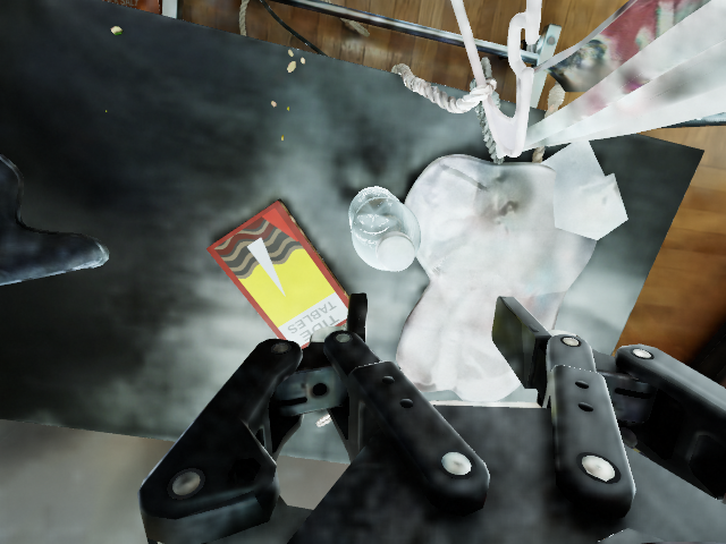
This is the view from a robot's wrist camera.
Which is the closer of the two, the white rope at <428, 93> or the clothes rack at <420, 31>? Tell me briefly. -> the white rope
Is the point at <597, 65> further back in the scene than the point at <50, 124>? -> no
In this photo, does the white coat hanger at <501, 126> lie less than 0.13 m from the point the shot was taken from? -> no
